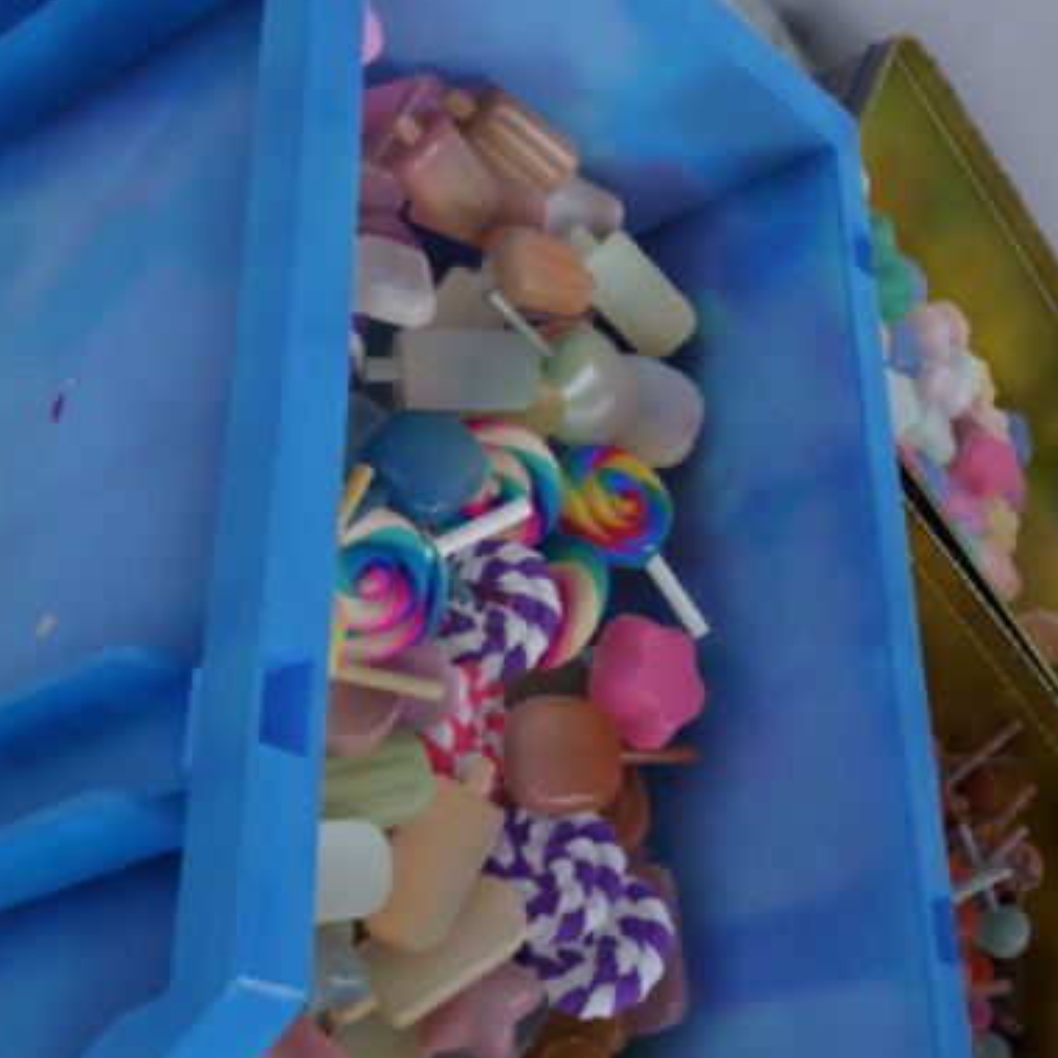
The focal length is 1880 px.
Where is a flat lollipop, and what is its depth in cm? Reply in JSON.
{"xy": [552, 767], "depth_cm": 31.1}
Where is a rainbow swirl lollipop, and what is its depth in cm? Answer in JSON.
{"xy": [580, 563], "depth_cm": 32.9}
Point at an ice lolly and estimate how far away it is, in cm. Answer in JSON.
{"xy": [549, 162], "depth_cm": 36.3}
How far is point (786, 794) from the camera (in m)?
0.326
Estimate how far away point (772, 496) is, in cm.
35.6
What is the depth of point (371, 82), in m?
0.361
